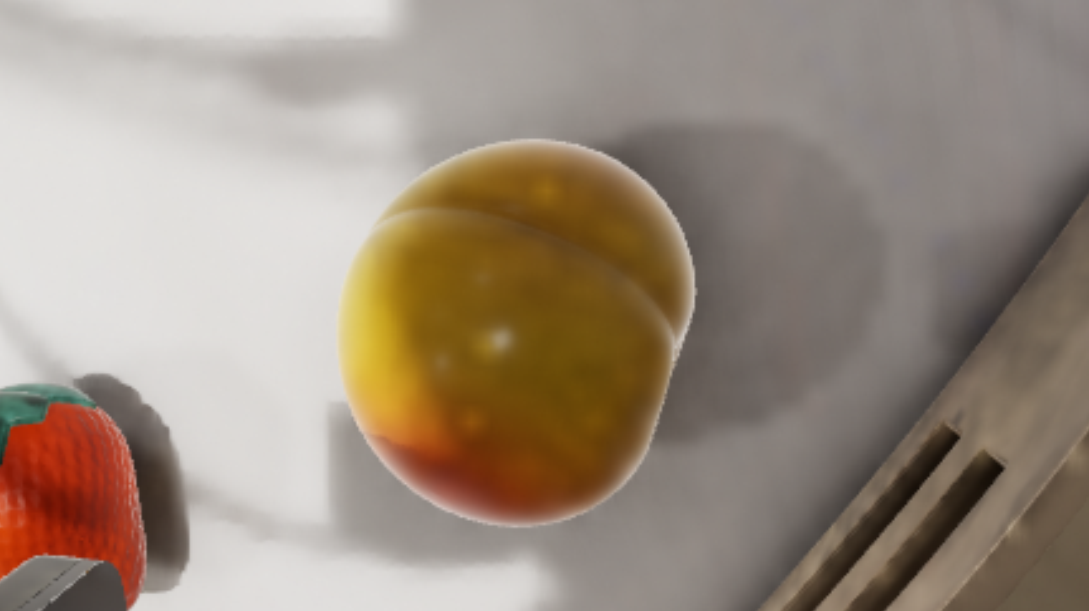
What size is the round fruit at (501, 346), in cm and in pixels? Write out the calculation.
Real span: about 5.7 cm
Edge pixels: (447, 511), (569, 143)
Span in the image = sqrt((569 - 447)^2 + (511 - 143)^2) = 388 px
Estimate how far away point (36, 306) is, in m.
0.189
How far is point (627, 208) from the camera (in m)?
0.138
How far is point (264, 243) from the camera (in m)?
0.187
